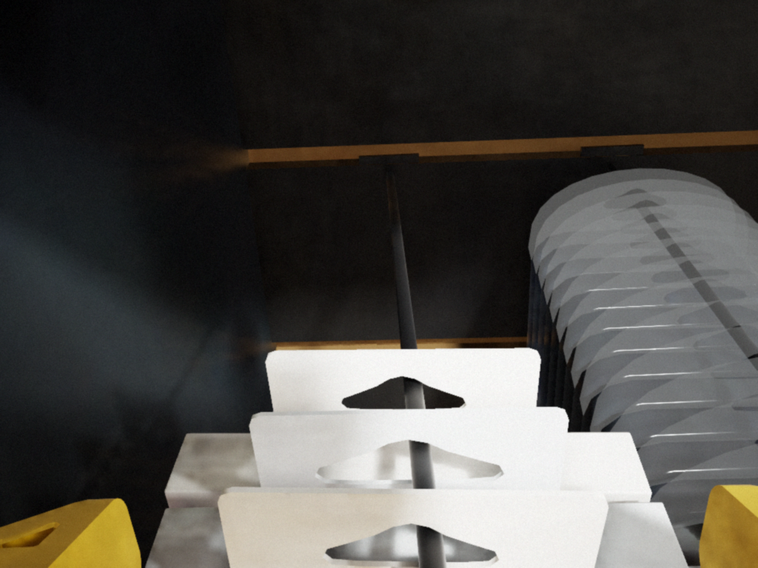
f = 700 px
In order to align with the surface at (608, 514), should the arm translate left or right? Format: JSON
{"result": "right"}

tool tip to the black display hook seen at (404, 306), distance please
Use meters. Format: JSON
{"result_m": 0.077}

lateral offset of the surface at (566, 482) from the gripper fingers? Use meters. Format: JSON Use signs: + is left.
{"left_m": -0.028}

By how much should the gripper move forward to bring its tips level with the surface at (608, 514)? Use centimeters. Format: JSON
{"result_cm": 1.8}

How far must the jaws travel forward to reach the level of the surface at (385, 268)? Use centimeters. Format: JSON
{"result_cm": 22.7}

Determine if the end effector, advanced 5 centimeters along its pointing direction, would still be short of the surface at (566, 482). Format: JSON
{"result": false}

